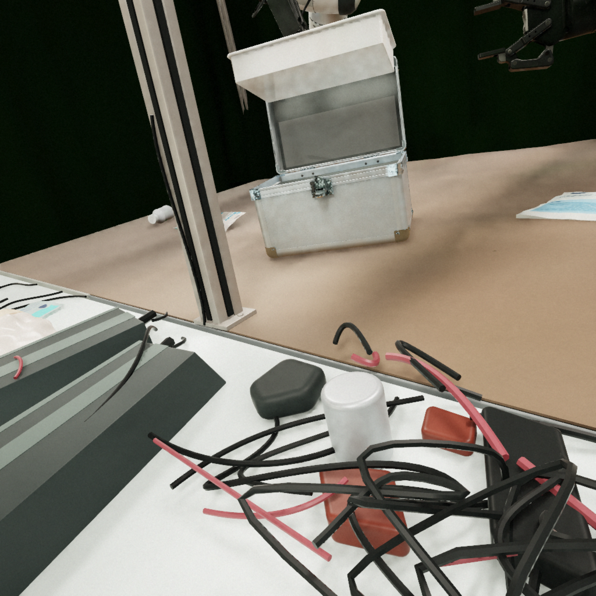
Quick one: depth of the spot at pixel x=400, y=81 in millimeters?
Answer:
1505 millimetres
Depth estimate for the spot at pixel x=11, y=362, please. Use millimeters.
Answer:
471 millimetres
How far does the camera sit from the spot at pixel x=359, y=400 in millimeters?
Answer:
265 millimetres
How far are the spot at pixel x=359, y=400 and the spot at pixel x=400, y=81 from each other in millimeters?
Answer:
1504 millimetres
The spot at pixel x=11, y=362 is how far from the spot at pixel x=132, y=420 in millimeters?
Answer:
227 millimetres
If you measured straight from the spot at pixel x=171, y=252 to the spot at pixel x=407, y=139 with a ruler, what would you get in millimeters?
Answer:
962 millimetres
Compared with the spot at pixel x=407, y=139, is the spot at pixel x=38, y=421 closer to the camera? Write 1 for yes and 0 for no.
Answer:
1
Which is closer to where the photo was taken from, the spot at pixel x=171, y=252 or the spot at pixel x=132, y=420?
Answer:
the spot at pixel x=132, y=420
